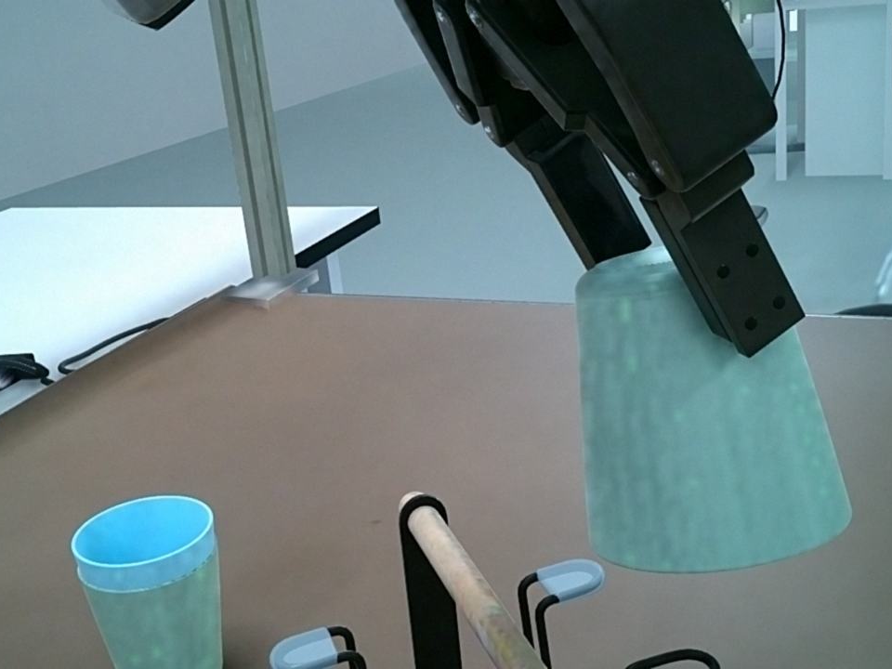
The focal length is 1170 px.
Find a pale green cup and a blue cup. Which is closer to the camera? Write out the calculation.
Pale green cup: pixel (679, 432), depth ≈ 31.8 cm
Blue cup: pixel (178, 531), depth ≈ 67.7 cm
Comparison: 31.8 < 67.7
Closer: pale green cup
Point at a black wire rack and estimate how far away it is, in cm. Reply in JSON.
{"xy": [434, 613], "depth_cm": 47.7}
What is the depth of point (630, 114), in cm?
25.3
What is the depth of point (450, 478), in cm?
87.5
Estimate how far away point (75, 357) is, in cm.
123.8
